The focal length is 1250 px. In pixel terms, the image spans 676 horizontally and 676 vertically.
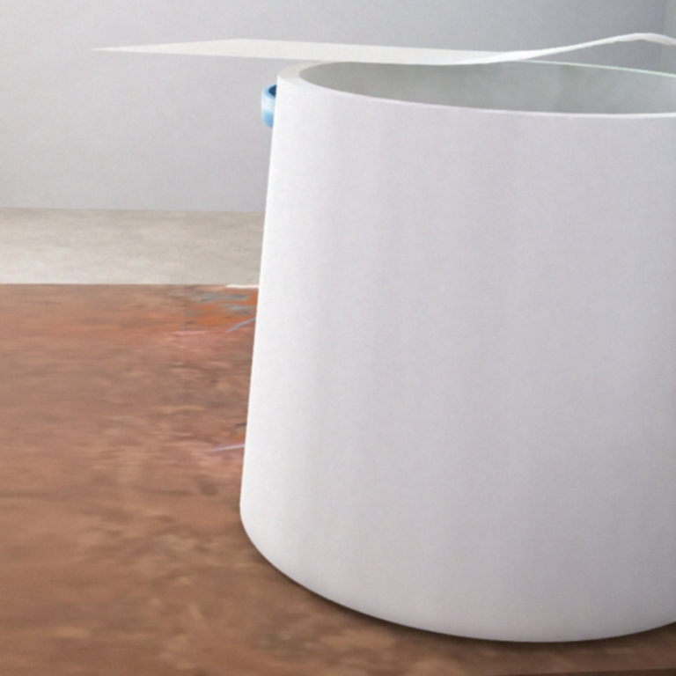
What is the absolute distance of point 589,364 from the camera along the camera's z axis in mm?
265

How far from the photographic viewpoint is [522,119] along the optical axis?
25.7 cm

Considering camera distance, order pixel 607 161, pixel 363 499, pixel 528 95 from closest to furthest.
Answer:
1. pixel 607 161
2. pixel 363 499
3. pixel 528 95

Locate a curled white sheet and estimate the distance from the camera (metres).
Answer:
(252,48), 0.330 metres

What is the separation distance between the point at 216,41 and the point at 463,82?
73 millimetres

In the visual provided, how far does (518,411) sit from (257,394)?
7.4cm

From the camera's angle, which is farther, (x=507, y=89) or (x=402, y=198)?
(x=507, y=89)

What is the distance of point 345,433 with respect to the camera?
28.1cm

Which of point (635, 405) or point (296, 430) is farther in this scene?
point (296, 430)

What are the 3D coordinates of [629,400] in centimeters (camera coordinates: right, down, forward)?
(6.3, 1.3, 26.9)

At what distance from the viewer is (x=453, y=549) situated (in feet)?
0.90

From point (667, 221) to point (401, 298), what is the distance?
2.30 inches

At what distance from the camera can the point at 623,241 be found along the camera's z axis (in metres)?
0.26

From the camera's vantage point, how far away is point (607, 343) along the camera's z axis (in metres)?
0.27

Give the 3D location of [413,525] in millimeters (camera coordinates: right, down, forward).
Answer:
(17, 41, 275)

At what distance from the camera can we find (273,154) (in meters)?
0.31

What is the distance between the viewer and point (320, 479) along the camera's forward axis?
287 mm

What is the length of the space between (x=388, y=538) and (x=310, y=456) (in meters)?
0.03
